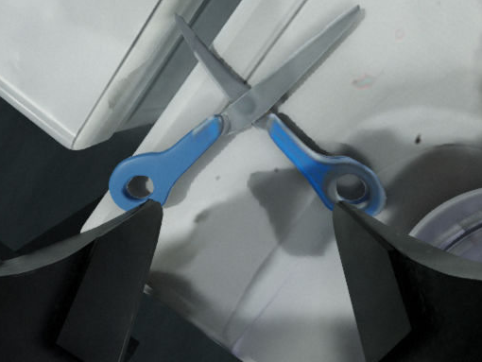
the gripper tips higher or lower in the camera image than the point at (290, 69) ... lower
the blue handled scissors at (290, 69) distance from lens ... 18.5 cm
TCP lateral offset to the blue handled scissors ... right 2.7 cm
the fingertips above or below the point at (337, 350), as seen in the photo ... above
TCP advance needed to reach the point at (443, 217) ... 1.7 cm
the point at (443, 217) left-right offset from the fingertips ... right 12.1 cm
